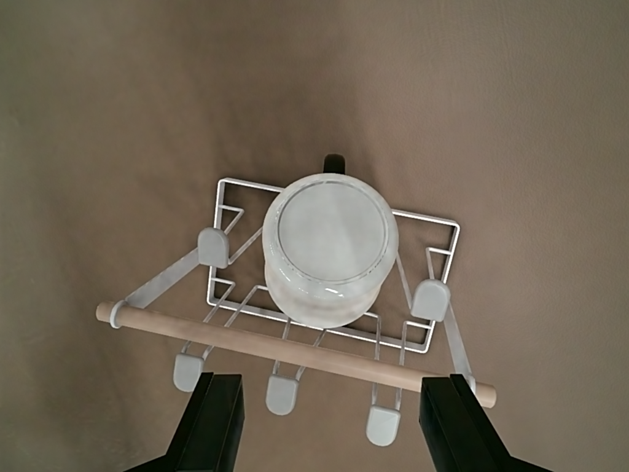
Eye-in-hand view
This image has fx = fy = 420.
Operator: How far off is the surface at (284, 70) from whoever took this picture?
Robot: Approximately 37.7 centimeters.
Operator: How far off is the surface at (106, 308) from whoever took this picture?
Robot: Approximately 26.4 centimeters.
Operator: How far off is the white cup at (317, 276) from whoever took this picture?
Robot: Approximately 24.7 centimeters.
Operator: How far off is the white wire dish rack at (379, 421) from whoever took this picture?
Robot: Approximately 27.3 centimeters.
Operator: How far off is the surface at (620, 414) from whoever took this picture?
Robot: Approximately 40.6 centimeters.
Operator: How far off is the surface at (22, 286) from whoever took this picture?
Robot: Approximately 48.5 centimeters.
